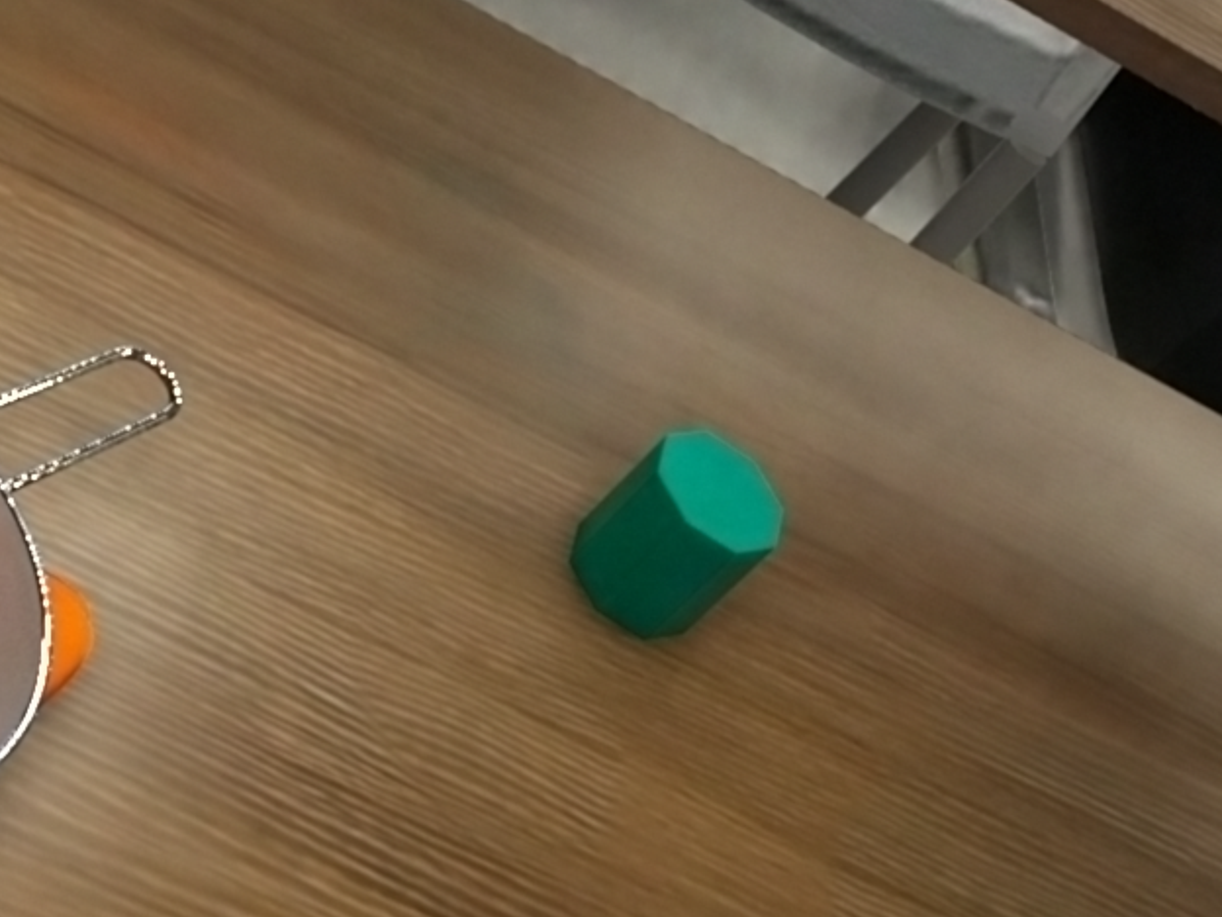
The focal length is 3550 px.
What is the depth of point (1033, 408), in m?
1.08
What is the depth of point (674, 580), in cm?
90.7
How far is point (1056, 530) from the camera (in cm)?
104.9
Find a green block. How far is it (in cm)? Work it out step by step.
Pixel: (657, 530)
Opposite edges: (601, 613), (750, 460)
Size in the image = sqrt((750 - 601)**2 + (613 - 460)**2) = 214 px
Actual size ~ 5.5 cm
Depth = focal length * actual size / size in the image = 3550 * 5.5 / 214 = 91.2 cm
